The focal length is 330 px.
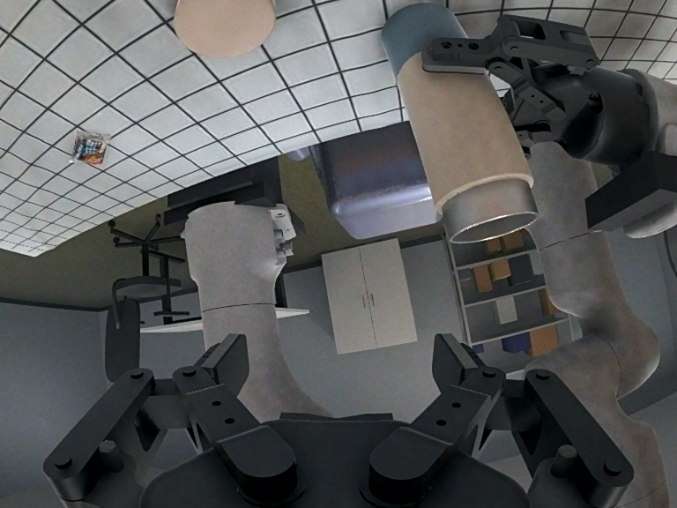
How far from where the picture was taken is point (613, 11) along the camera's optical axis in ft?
0.556

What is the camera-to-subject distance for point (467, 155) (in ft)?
0.531

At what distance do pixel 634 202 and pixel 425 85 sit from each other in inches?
6.03

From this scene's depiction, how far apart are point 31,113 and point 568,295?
0.625 meters

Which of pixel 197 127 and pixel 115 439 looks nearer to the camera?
pixel 115 439

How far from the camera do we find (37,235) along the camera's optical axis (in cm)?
40.7

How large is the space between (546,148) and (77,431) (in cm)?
50.7

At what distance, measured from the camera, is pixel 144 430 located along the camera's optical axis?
92 mm

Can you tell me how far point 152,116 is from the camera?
0.257 metres

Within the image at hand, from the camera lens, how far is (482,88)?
168 mm

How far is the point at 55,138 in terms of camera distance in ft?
0.756

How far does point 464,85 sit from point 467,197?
67 mm

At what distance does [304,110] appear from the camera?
0.993 ft

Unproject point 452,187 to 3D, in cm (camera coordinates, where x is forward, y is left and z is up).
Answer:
(16.8, -6.1, 3.5)

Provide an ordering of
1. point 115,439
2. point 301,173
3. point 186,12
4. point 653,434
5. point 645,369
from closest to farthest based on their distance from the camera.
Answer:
point 115,439
point 186,12
point 653,434
point 645,369
point 301,173

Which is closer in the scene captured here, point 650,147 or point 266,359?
point 650,147

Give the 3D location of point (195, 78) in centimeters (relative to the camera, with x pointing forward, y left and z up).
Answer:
(22.7, 11.5, 14.2)
